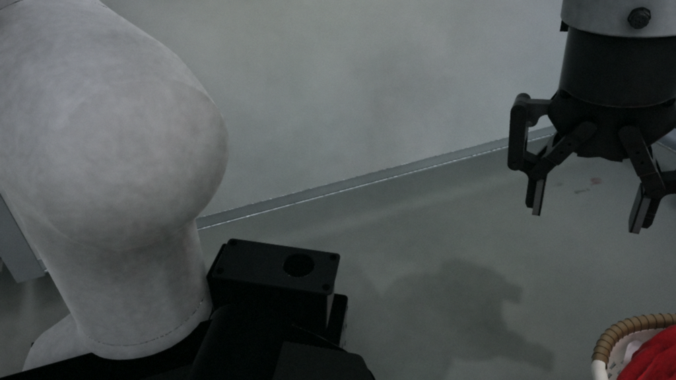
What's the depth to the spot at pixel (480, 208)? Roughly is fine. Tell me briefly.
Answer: The camera is 29 inches from the spot at pixel (480, 208).
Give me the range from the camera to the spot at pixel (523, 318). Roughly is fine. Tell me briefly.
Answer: I'd say 23 inches.
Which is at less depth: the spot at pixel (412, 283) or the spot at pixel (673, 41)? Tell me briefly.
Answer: The spot at pixel (673, 41) is closer.
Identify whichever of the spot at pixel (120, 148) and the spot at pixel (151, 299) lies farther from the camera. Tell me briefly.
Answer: The spot at pixel (151, 299).
